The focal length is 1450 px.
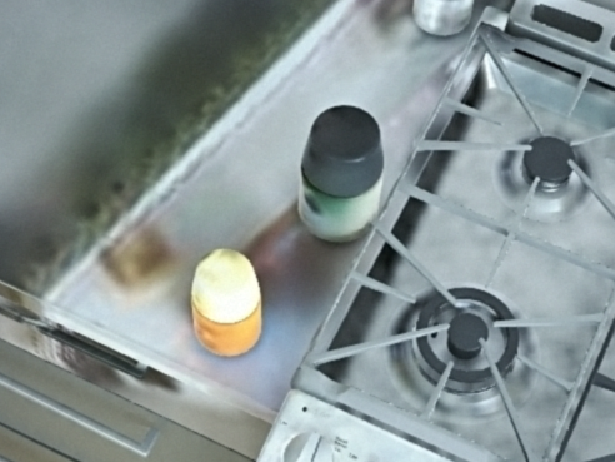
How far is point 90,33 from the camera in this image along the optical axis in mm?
1764

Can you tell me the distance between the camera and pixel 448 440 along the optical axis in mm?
1480

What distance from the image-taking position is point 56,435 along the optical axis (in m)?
1.975

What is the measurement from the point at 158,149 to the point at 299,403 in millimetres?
363

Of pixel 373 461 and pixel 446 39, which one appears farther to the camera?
pixel 446 39

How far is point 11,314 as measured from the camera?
163.1 cm

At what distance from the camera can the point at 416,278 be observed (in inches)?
65.46

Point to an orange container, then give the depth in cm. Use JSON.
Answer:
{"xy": [235, 311], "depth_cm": 146.6}

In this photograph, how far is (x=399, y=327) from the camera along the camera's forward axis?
1.624 m

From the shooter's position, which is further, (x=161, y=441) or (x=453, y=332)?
(x=161, y=441)

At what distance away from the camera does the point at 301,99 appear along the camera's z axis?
1.725m

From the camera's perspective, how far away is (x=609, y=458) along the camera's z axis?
58.10 inches

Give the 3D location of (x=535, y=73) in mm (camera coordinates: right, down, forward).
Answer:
(277, -191, 1766)

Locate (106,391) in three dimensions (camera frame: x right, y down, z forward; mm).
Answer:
(-243, 194, 1751)

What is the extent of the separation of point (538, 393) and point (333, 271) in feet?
0.859

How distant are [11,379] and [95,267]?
269mm

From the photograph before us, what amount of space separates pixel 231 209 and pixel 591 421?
0.461m

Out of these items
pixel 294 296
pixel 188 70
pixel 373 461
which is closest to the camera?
pixel 373 461
